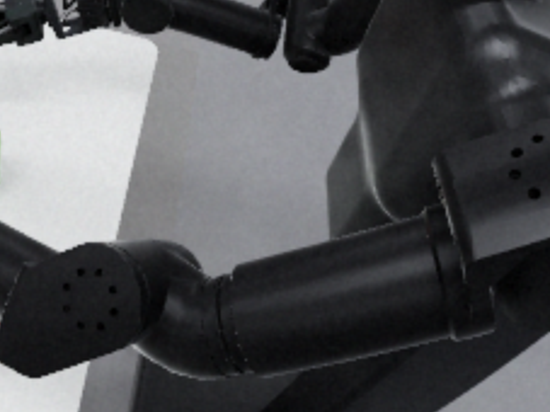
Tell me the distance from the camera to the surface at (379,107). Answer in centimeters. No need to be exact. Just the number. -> 57
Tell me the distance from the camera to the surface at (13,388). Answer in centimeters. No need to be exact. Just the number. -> 72
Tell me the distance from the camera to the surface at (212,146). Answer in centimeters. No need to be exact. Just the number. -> 225
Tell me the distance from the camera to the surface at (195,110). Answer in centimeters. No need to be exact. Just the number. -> 234
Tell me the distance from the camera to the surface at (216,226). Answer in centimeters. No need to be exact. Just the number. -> 202
